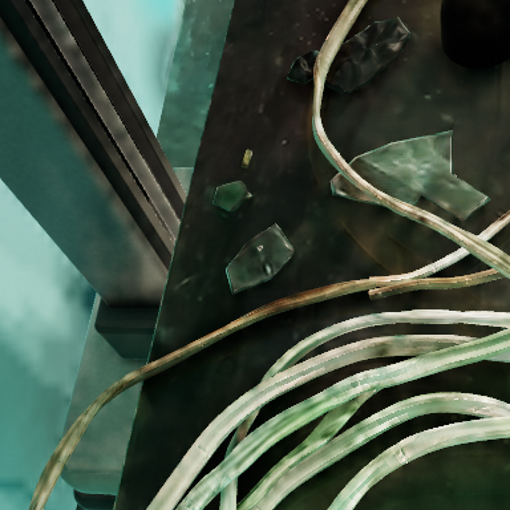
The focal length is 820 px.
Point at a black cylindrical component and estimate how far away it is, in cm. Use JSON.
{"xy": [486, 13], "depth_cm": 38.4}
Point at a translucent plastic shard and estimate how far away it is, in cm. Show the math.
Location: (271, 243)
Opposite edges: (229, 282), (287, 239)
Size in pixels = √((287 - 229)² + (282 - 239)²) = 72 px
Actual size ≈ 3.4 cm
Depth = focal length · actual size / size in pixels = 820 · 3.4 / 72 = 38.7 cm
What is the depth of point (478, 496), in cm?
31.9
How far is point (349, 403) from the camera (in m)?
0.331
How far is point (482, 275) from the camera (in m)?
0.338
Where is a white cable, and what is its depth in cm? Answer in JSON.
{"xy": [477, 348], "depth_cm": 32.2}
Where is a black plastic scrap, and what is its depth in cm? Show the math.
Location: (347, 68)
Opposite edges: (328, 87), (402, 22)
Size in pixels = √((402 - 328)² + (87 - 22)²) = 98 px
Actual size ≈ 5.4 cm
Depth = focal length · actual size / size in pixels = 820 · 5.4 / 98 = 45.2 cm
